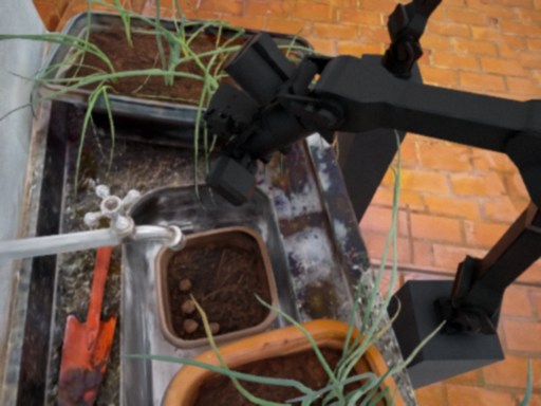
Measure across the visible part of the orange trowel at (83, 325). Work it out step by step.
Physical span ~ 7.7 cm
Opposite edges: (66, 323), (113, 330)
Span in the image = sqrt((113 - 66)**2 + (330 - 323)**2) = 48 px
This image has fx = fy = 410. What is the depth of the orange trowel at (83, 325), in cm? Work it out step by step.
Depth = focal length * physical span / span in the image = 410 * 7.7 / 48 = 65.8 cm
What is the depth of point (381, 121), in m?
0.43
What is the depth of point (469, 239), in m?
1.80
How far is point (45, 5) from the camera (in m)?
1.93
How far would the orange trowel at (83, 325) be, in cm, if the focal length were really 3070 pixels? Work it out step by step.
Depth = focal length * physical span / span in the image = 3070 * 7.7 / 48 = 492.5 cm
